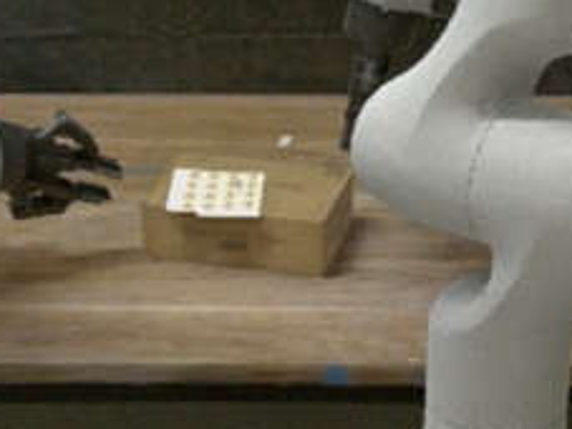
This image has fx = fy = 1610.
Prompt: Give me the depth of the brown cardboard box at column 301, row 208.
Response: The brown cardboard box at column 301, row 208 sits about 176 centimetres away.

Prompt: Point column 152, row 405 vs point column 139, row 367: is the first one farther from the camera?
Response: Yes.

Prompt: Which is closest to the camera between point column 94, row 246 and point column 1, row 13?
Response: It looks like point column 94, row 246 is nearer.

